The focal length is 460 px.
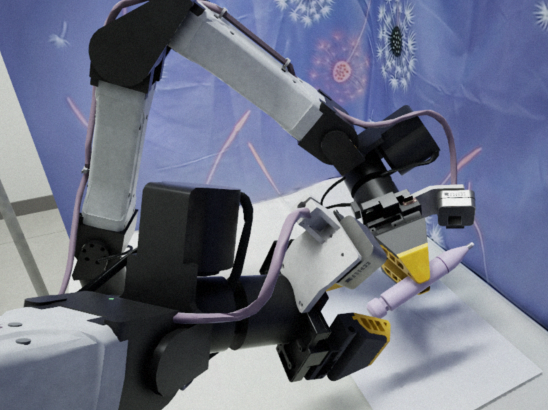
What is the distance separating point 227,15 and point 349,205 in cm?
26.4

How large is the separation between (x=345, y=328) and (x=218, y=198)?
0.464 ft

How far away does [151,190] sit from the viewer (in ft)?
1.003

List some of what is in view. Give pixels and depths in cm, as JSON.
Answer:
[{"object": "light purple tapered cylinder", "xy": [442, 265], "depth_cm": 48.3}]

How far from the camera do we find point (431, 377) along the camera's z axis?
0.529 meters

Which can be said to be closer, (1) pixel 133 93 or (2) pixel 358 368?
(2) pixel 358 368

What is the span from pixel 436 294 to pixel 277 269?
454 millimetres

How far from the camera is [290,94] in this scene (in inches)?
20.58

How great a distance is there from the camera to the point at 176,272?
299 mm

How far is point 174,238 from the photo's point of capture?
29.9cm

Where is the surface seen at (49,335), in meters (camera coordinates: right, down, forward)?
(-0.097, 0.057, 0.208)

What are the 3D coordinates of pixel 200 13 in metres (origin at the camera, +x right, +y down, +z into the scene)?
(-0.075, -0.198, 0.479)

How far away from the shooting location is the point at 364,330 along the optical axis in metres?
0.359

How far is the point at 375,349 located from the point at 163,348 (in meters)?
0.193

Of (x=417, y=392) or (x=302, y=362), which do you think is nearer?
(x=302, y=362)

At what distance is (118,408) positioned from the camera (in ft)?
0.767

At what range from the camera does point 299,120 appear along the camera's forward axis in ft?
1.741
